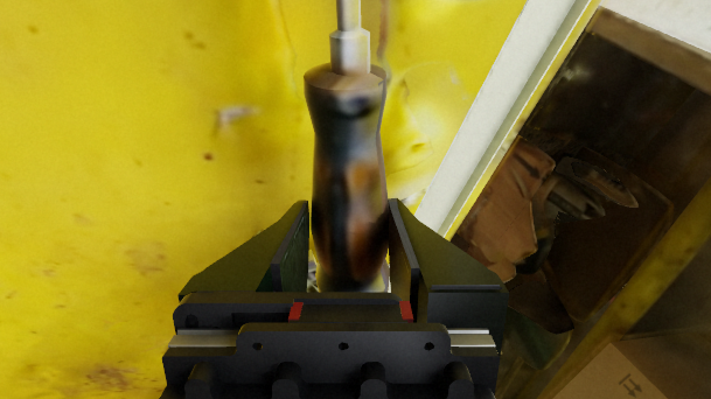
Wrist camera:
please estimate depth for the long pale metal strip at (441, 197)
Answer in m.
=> 0.287 m.
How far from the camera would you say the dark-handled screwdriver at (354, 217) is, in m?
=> 0.161 m.
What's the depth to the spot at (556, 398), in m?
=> 0.848 m.
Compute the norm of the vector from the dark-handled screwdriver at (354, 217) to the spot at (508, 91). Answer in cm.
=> 14.2 cm.
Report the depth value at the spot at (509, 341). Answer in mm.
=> 1400 mm.
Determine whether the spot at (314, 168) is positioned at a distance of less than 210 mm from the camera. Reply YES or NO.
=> YES.
